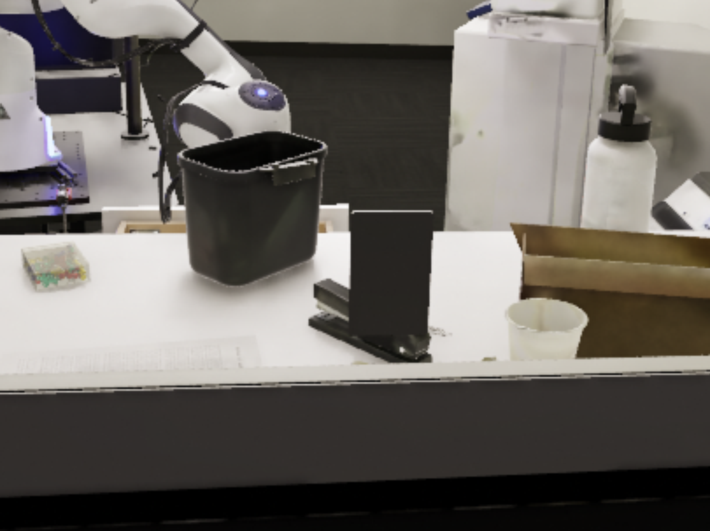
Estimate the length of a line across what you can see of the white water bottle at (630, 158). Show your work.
Real span ≈ 8.8 cm
Edges: (587, 155), (655, 161)
Span in pixels = √((655 − 587)² + (161 − 155)²) = 68 px
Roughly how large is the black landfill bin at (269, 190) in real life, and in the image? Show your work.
Real span ≈ 18.3 cm
Edges: (185, 216), (320, 201)
Span in pixels = √((320 − 185)² + (216 − 201)²) = 136 px
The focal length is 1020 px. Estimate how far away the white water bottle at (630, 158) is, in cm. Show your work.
Depth = focal length × real span / span in pixels = 1020 × 8.8 / 68 = 132.0 cm
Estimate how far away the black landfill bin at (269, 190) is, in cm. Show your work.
Depth = focal length × real span / span in pixels = 1020 × 18.3 / 136 = 137.2 cm
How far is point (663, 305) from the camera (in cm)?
113.9
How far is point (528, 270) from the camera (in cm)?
113.3
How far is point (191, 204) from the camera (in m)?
1.326
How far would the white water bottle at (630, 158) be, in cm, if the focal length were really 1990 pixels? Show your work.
Depth = focal length × real span / span in pixels = 1990 × 8.8 / 68 = 257.5 cm
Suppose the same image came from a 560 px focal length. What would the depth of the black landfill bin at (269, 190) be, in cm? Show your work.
Depth = focal length × real span / span in pixels = 560 × 18.3 / 136 = 75.4 cm
